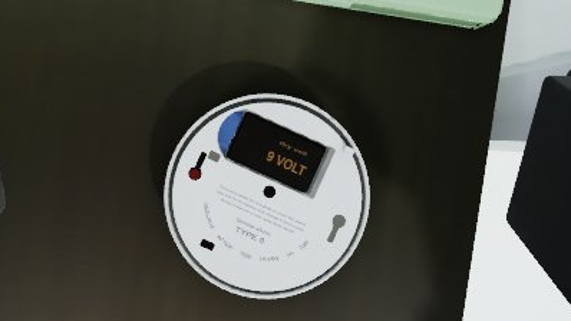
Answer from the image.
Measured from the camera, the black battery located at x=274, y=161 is 28cm away.
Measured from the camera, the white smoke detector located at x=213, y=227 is 27cm away.
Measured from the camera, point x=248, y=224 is 27cm away.
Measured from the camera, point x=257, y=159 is 27cm away.
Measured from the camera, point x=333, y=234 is 28cm away.
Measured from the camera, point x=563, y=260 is 7cm away.
